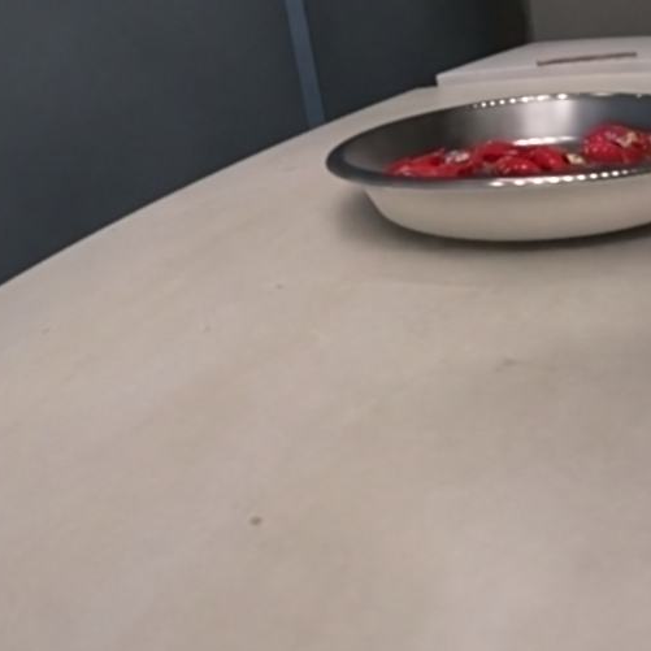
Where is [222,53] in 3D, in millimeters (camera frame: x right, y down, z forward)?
(-194, -469, 917)

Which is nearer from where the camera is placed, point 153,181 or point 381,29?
point 153,181

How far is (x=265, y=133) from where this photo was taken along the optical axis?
3.424 ft

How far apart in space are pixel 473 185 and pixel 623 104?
218 mm

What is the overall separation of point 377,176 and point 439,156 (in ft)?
0.388

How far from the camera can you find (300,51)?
110.0 centimetres

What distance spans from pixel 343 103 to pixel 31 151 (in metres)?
0.800

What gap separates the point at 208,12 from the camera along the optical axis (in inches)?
34.27

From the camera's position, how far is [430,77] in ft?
5.476

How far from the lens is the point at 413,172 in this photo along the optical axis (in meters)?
0.285

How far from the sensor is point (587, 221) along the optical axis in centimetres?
20.7

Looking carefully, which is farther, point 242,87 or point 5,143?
point 242,87

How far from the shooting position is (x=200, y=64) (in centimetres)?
87.8

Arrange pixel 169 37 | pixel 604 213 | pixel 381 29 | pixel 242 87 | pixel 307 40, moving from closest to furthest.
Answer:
pixel 604 213 < pixel 169 37 < pixel 242 87 < pixel 307 40 < pixel 381 29

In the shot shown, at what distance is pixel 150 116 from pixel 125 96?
2.18 inches

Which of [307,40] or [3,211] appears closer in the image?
[3,211]

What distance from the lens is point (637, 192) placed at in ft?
0.640

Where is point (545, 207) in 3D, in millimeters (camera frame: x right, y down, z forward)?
(84, -45, 205)

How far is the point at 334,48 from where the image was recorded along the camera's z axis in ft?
3.953

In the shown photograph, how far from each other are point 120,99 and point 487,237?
2.321ft

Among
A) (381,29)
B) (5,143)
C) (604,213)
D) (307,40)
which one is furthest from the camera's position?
(381,29)

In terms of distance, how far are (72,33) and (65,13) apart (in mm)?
30

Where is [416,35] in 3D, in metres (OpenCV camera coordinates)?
(0.254, -0.878, 1.560)
